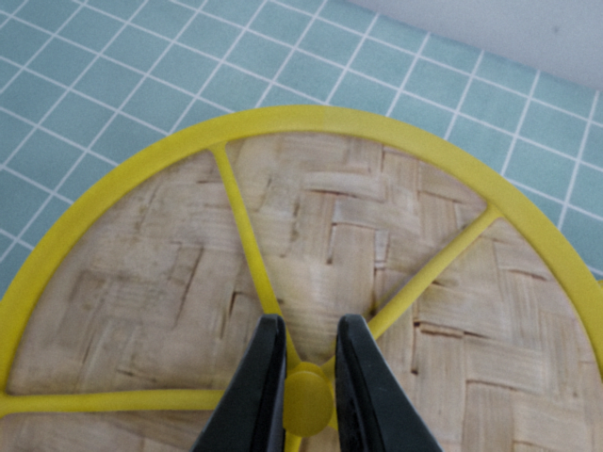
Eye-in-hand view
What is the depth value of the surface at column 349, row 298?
106 millimetres.
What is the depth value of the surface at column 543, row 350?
109 millimetres.
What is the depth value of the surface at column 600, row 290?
123 millimetres.
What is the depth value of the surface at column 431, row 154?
140 millimetres.
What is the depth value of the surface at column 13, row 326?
117 millimetres.
